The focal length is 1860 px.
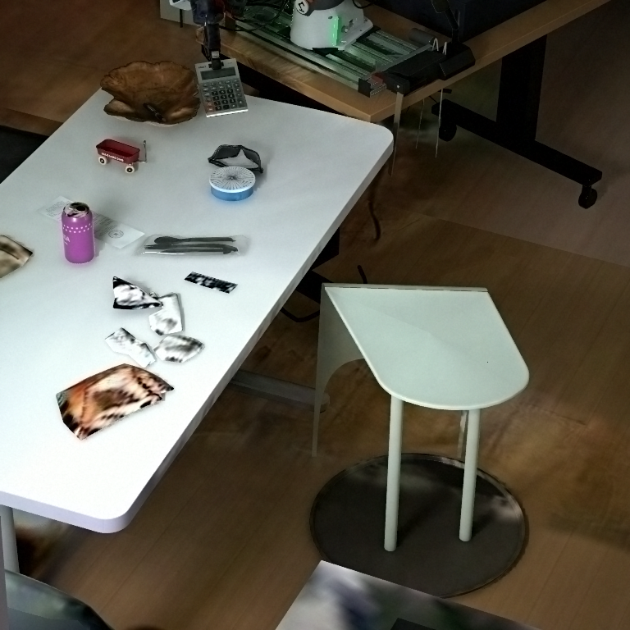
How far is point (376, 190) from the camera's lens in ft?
18.419

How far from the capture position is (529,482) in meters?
4.521

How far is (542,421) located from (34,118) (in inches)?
83.54

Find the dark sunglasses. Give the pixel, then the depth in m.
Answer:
(233, 152), 4.311 m

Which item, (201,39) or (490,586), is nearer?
(490,586)

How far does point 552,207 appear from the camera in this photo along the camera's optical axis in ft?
18.212

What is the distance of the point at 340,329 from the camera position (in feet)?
13.973

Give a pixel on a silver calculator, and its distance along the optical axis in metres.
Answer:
(226,86), 4.336 metres

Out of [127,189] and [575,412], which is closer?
[127,189]

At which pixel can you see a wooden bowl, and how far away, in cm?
(174,93), 453.9 cm

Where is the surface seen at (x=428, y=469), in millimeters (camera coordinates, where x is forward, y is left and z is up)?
(4548, -278, -379)

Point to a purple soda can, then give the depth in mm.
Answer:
(75, 226), 3892 mm

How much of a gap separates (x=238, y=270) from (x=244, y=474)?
0.761m

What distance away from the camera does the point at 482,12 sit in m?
4.794

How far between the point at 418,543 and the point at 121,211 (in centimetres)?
103.6

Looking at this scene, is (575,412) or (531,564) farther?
(575,412)

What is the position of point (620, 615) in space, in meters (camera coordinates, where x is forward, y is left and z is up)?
(4.153, -0.683, -0.672)

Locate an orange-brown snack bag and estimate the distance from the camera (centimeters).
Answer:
[116, 393], 356.5 centimeters

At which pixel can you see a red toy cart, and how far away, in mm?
(116, 148), 4303 mm

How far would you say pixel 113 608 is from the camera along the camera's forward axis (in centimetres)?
415.2

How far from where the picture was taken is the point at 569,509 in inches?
174.87

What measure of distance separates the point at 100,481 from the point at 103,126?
4.263 ft

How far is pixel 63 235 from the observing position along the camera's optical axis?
3927mm
